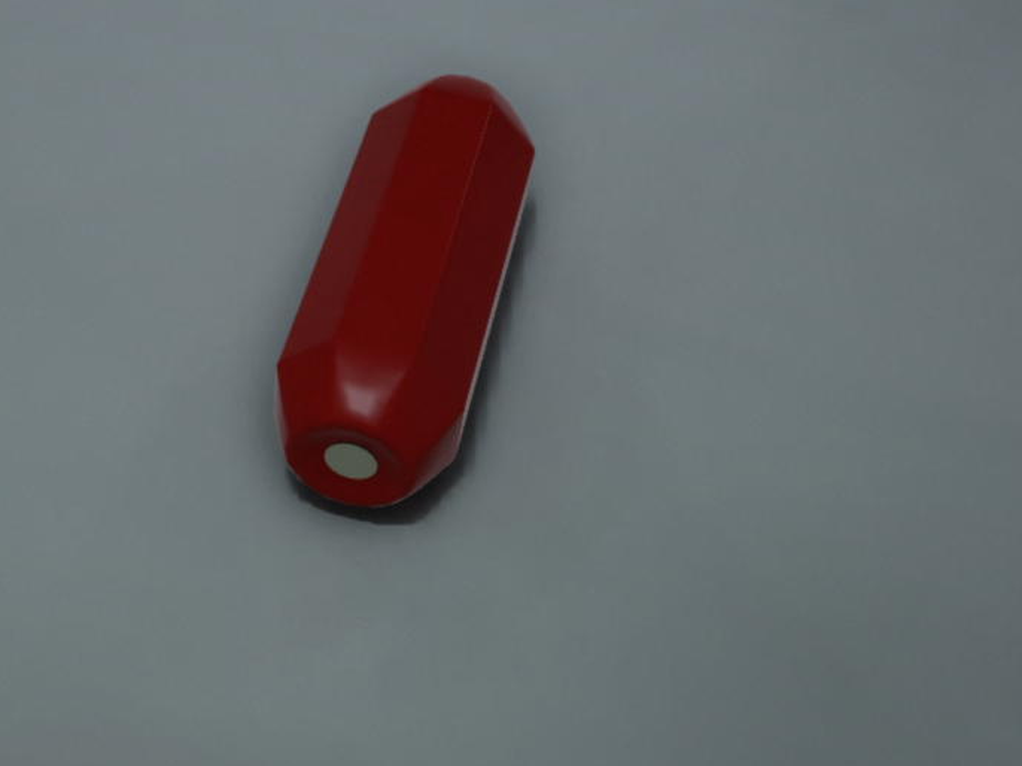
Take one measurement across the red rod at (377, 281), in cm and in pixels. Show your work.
Real span ≈ 1.9 cm
Endpoints: (314, 264), (494, 314)
Apparent span = √((494 - 314)² + (314 - 264)²) = 187 px
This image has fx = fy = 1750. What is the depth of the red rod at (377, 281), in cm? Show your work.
Depth = focal length × real span / apparent span = 1750 × 1.9 / 187 = 17.8 cm
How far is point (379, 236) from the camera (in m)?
0.17
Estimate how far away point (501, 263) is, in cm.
18.0
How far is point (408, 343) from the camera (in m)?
0.17
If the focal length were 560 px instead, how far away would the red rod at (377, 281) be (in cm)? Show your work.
Depth = focal length × real span / apparent span = 560 × 1.9 / 187 = 5.7 cm
